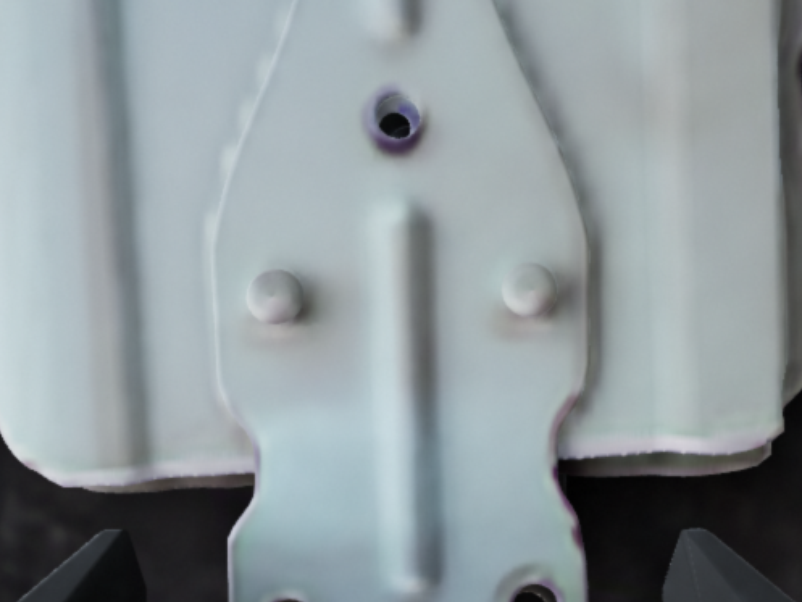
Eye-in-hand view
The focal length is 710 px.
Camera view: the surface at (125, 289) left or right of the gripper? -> left
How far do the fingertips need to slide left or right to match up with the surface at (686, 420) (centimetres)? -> 3.9 cm right
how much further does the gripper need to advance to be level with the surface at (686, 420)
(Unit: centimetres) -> 1.2 cm
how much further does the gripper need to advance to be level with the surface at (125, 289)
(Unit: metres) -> 0.020 m
